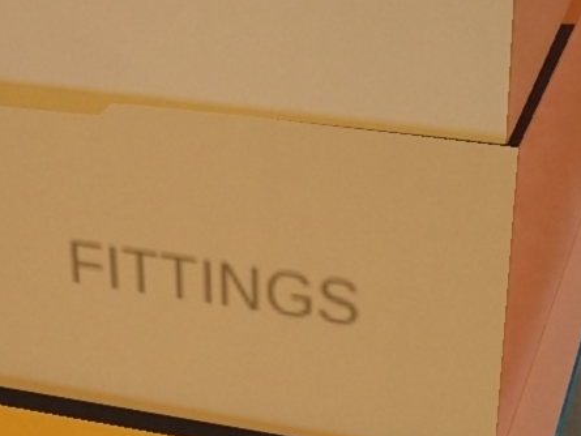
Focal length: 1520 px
**The pale yellow carton @ <210, 324> and the spot at pixel <547, 145>: distance? A rough figure will do.**
Between the pale yellow carton @ <210, 324> and the spot at pixel <547, 145>, the distance is 9 centimeters.

**Order the spot at pixel <325, 34> and the spot at pixel <187, 404> by distance to the camera: which is closest?**
The spot at pixel <325, 34> and the spot at pixel <187, 404> differ in depth, and the closer of them is the spot at pixel <325, 34>.

**Tell me the distance between the spot at pixel <321, 358> and the spot at pixel <145, 317>. A rough figure will do.**
Measured point to point, the spot at pixel <321, 358> and the spot at pixel <145, 317> are 5 centimeters apart.

**Tell me the distance between the camera and the pale yellow carton @ <210, 324>. A rough figure will do.**
The camera sees the pale yellow carton @ <210, 324> at a depth of 38 centimeters.

**How far away from the viewer does the spot at pixel <145, 317> sit? A rough figure will do.**
The spot at pixel <145, 317> is at a depth of 38 centimeters.

**For this image, determine the depth of the spot at pixel <499, 73>. A rough figure will do.**
The distance between the lens and the spot at pixel <499, 73> is 33 centimeters.

**Which one is farther, camera-wise: the spot at pixel <438, 13> or the spot at pixel <547, 145>?**
From the camera's viewpoint, the farther of the spot at pixel <438, 13> and the spot at pixel <547, 145> is the spot at pixel <547, 145>.

